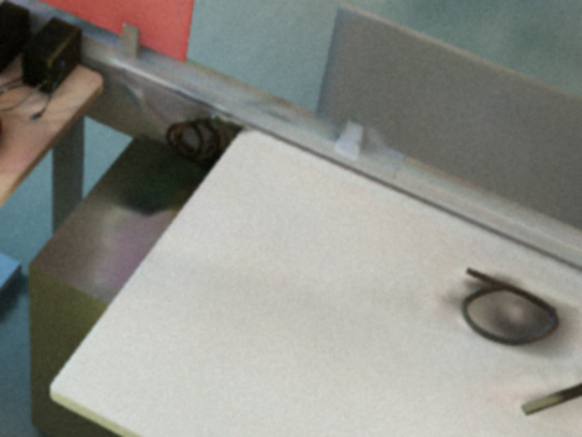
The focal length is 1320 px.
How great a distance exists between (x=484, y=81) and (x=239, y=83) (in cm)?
57.0

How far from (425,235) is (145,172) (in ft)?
2.059

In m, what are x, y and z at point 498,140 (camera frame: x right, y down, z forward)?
(0.395, -0.149, 2.554)

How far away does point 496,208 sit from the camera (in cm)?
266.0

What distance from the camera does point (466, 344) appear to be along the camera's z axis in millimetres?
2470

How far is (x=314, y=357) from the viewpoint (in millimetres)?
2405

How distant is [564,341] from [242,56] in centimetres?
180.4

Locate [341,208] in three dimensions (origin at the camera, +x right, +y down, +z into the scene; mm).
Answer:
(99, -20, 2647)

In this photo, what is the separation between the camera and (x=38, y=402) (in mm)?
2996

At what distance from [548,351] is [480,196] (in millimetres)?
361

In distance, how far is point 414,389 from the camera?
2390 mm

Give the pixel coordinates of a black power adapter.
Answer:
(13, 34)

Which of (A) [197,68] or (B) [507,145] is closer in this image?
(B) [507,145]

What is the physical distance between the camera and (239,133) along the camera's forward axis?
9.173 ft

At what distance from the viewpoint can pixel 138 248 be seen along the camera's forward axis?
270.1 centimetres

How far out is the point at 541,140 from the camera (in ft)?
8.229

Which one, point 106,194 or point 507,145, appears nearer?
point 507,145
